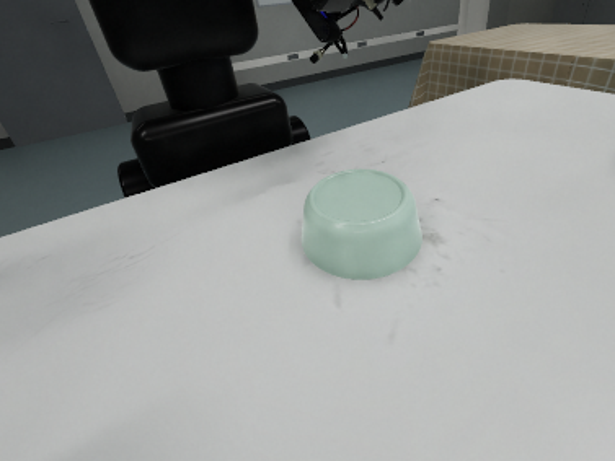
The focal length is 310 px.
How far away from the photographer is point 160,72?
0.47 m

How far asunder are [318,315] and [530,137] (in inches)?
15.70

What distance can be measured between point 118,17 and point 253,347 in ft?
1.45

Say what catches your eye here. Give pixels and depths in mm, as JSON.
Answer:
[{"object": "green bowl", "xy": [372, 228], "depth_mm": 241}]

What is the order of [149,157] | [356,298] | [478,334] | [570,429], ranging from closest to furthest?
[570,429]
[478,334]
[356,298]
[149,157]

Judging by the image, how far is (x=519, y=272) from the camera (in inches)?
9.62

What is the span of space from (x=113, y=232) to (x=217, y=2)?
344mm

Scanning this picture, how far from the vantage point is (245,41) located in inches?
17.64

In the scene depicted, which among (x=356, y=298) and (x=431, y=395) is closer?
(x=431, y=395)

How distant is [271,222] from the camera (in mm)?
339

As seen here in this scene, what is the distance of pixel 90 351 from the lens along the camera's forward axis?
0.26 metres

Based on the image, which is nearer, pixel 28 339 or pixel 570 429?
pixel 570 429

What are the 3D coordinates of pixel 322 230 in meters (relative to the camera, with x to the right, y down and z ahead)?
(0.014, -0.006, 0.257)

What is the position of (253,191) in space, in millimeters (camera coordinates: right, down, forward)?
(-65, -59, 392)

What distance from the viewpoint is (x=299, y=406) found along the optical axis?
0.20 m

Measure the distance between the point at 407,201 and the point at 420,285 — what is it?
0.221 feet

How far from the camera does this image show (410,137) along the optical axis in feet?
1.48

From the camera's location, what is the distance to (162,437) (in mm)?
207
